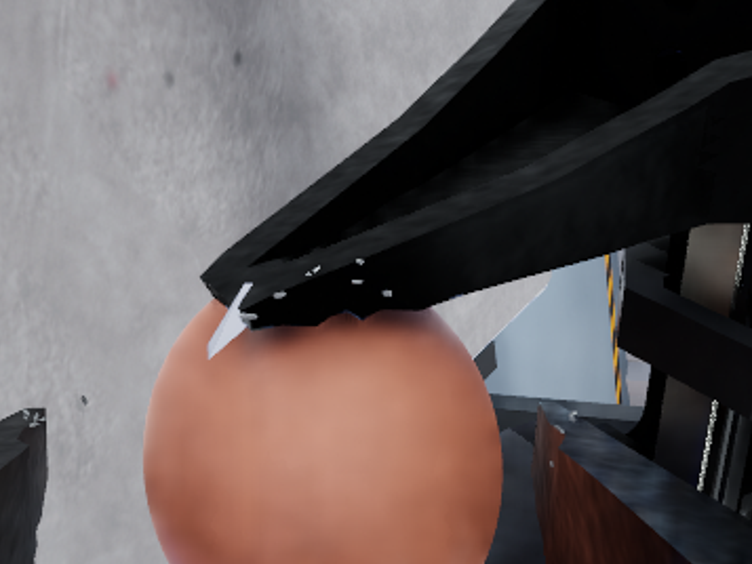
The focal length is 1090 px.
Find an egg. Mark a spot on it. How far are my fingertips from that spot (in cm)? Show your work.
Where the fingertips would meet: pixel (289, 452), depth ≈ 13.6 cm
Egg: pixel (388, 478), depth ≈ 10.3 cm
Ahead = object depth − fingertip depth = 10.3 − 13.6 = -3.3 cm
Right of the fingertips ≈ 1.0 cm
Down from the fingertips ≈ -0.3 cm
Total distance = √(ahead² + right² + down²) = √((-3.3)² + 1.0² + (-0.3)²) = 3.5 cm
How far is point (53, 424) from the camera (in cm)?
41.2
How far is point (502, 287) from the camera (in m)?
0.787
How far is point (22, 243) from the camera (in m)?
0.397
